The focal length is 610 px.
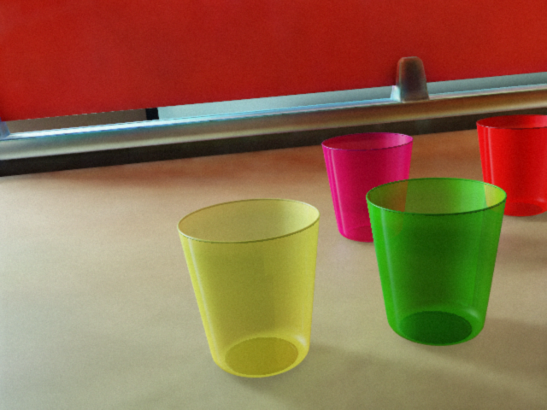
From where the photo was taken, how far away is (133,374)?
1.137 ft

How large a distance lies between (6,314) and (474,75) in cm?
86.3

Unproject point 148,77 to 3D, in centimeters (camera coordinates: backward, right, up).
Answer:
(-96.9, -20.0, 20.4)

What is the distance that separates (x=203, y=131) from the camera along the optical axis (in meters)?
0.97

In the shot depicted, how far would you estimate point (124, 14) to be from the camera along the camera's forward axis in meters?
0.94

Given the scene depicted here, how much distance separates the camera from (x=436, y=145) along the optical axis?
90.3cm

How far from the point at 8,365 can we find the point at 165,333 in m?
0.10

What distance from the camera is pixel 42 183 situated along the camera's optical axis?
863 millimetres

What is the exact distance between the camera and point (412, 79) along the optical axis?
1008 millimetres

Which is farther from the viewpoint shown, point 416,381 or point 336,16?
point 336,16

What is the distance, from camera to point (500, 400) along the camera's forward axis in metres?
0.30

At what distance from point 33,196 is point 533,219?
0.59 meters

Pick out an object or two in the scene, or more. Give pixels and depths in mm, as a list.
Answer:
- green plastic cup (430, 252): 321 mm
- yellow plastic cup (248, 294): 305 mm

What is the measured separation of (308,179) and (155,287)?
1.105 feet

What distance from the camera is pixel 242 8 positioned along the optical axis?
962 mm

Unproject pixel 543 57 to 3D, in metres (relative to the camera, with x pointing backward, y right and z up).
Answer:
(-1.051, 0.467, 0.255)

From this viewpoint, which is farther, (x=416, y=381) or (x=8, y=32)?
(x=8, y=32)

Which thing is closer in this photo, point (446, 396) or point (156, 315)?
point (446, 396)
